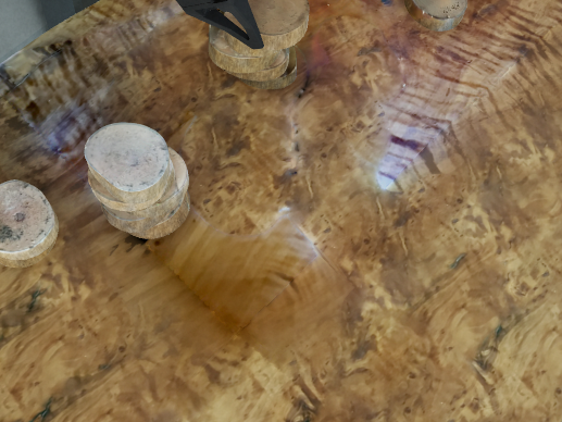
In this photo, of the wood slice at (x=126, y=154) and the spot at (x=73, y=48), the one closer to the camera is the wood slice at (x=126, y=154).
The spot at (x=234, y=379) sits 75.7 cm from the camera.
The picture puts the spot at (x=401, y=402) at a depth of 75.7 cm.
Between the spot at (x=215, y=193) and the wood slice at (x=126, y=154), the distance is 14.5 cm.
